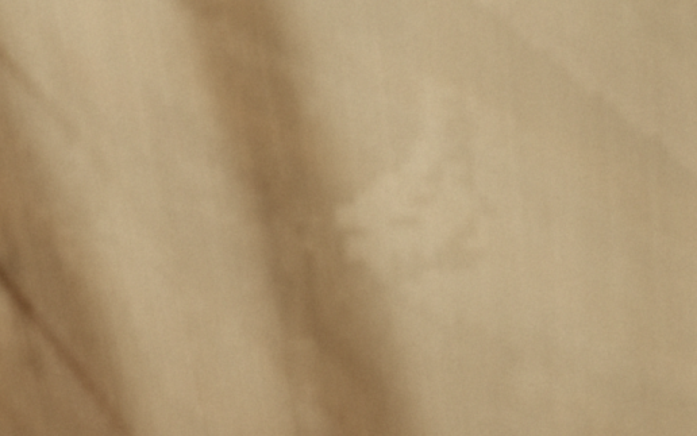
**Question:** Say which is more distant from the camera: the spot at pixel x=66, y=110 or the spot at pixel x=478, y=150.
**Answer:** The spot at pixel x=66, y=110.

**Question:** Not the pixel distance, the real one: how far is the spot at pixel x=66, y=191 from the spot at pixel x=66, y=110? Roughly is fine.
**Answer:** Approx. 4 centimetres.

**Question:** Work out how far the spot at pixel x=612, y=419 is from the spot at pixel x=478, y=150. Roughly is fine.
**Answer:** Approx. 9 centimetres.

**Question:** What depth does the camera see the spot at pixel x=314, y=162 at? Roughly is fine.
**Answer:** Approx. 74 centimetres.

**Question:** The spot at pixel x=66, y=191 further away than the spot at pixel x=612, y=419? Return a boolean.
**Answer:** True

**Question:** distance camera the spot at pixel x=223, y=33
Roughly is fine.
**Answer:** Approx. 74 centimetres.

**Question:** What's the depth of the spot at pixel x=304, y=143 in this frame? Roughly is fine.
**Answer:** Approx. 74 centimetres.

